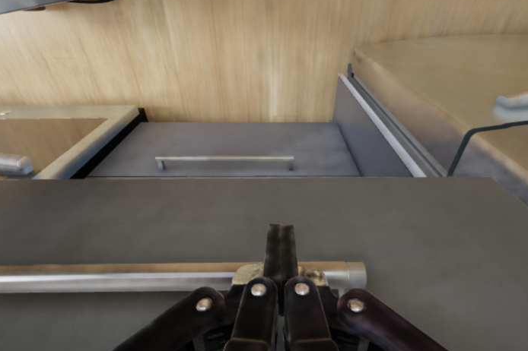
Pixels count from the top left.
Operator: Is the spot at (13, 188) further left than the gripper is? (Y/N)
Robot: Y.
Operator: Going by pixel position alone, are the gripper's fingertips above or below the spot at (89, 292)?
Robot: Above.
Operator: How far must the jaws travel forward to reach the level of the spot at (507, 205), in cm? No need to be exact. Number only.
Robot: 8
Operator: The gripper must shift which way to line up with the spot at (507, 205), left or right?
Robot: right
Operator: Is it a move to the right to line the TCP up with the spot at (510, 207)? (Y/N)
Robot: Y.
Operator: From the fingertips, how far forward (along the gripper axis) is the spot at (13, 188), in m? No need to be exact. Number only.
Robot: 0.10
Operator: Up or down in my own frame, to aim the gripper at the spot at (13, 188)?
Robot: down
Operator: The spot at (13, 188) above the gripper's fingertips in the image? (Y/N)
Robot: Y.
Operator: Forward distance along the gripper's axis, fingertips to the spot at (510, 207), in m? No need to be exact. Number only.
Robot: 0.07
